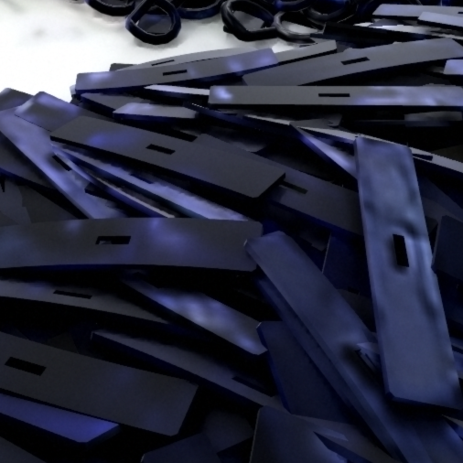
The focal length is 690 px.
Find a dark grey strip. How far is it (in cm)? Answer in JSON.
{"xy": [408, 55], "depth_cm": 29.7}
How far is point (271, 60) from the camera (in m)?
0.313
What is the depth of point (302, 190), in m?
0.230
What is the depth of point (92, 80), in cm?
32.2
